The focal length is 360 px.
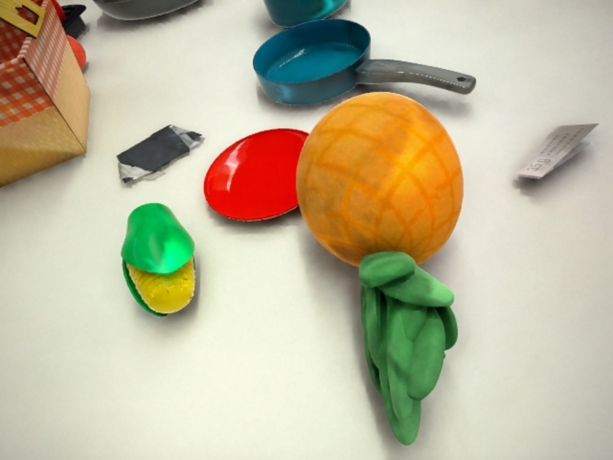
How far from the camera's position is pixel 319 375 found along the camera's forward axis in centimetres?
18.2

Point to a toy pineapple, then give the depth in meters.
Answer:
(390,156), 0.158 meters

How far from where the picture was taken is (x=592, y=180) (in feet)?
0.715

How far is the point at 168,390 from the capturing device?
0.636 ft

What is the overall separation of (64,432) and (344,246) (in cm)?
17.9

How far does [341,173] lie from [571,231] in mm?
140

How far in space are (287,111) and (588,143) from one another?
0.749 feet

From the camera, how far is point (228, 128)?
0.335 m

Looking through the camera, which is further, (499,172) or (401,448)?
(499,172)

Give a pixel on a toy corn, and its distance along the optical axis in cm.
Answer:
(163, 280), 19.8 cm

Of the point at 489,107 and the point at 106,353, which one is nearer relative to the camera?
the point at 106,353

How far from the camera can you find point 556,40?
31.1cm

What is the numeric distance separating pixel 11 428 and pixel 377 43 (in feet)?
1.390

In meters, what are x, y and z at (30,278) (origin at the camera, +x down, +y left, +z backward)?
(0.036, 0.207, -0.269)

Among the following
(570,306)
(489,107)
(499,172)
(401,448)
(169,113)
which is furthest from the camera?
(169,113)

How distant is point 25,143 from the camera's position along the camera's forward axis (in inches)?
12.84

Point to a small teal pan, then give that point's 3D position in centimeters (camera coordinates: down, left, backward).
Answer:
[342,56], at (-17.9, -3.7, -36.9)

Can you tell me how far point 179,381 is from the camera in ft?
0.642

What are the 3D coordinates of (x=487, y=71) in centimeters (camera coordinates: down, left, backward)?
(-13.5, -15.4, -30.6)

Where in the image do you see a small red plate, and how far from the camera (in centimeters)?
(256, 173), 28.5 centimeters

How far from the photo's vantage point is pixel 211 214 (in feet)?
0.887
